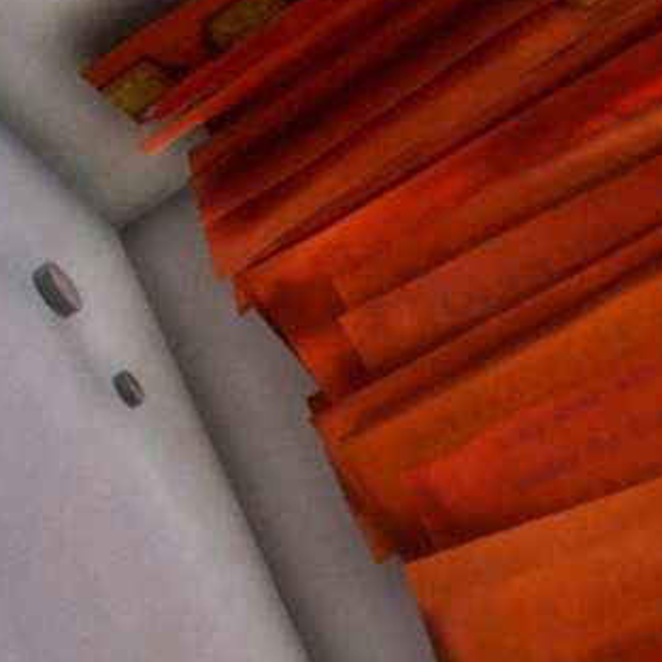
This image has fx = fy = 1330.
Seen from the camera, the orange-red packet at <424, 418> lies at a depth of 17.7 cm.
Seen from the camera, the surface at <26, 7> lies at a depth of 22.6 cm.
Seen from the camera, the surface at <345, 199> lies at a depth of 20.6 cm.
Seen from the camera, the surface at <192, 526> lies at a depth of 20.4 cm.
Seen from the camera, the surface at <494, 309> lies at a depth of 18.2 cm.
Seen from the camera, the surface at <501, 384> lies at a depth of 17.6 cm.
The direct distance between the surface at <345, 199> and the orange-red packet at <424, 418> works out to 4.4 cm.
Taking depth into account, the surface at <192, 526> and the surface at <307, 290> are 4.2 cm apart.
